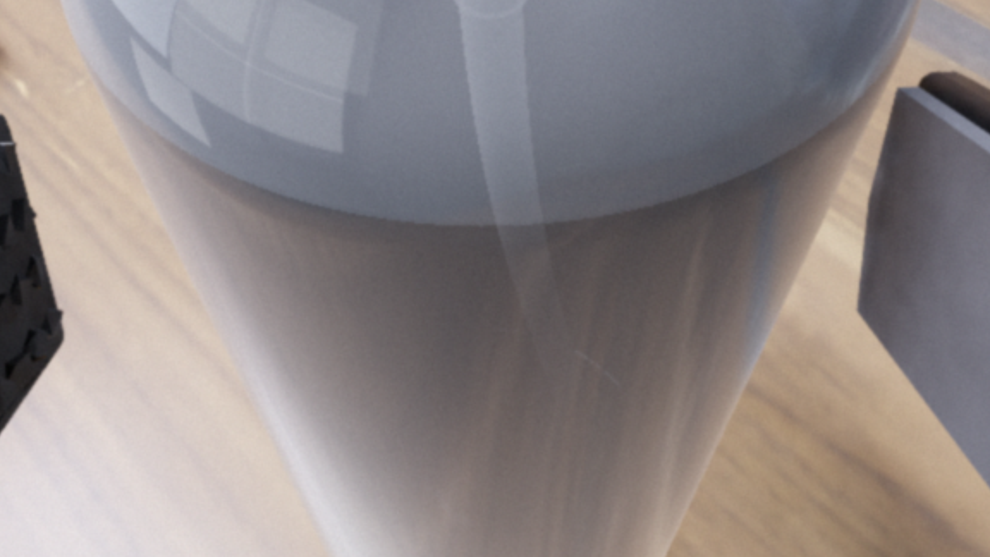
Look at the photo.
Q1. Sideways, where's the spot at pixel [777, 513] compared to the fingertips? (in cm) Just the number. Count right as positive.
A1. 6.0

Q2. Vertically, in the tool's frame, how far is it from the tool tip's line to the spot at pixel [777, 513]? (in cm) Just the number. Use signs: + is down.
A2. 8.5

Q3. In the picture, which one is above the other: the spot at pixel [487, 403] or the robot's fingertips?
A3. The robot's fingertips.

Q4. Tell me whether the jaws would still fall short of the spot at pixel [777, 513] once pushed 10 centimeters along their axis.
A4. Nope.

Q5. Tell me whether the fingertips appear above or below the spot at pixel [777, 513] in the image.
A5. Above.

